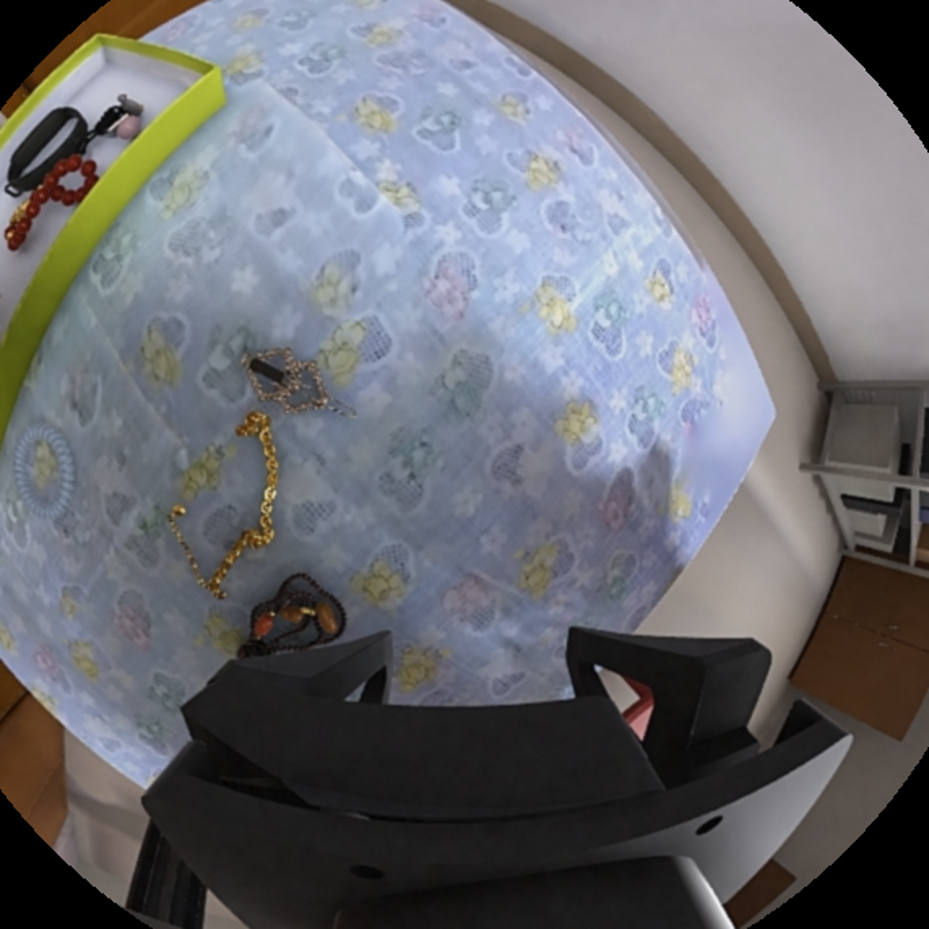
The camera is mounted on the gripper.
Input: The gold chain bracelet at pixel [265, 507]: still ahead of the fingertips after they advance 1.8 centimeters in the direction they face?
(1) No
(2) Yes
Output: (2)
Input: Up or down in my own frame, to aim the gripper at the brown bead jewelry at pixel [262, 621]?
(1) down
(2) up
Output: (1)
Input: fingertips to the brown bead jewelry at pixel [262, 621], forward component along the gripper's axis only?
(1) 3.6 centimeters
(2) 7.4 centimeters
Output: (1)
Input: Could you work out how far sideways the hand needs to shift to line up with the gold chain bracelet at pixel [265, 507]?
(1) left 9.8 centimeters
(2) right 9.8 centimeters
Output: (1)
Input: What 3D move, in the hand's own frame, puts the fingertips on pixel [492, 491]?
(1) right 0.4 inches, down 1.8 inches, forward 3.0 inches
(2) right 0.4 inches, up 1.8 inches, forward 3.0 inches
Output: (2)
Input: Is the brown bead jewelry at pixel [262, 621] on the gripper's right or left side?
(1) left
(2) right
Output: (1)
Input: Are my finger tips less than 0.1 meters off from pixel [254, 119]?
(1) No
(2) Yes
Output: (1)
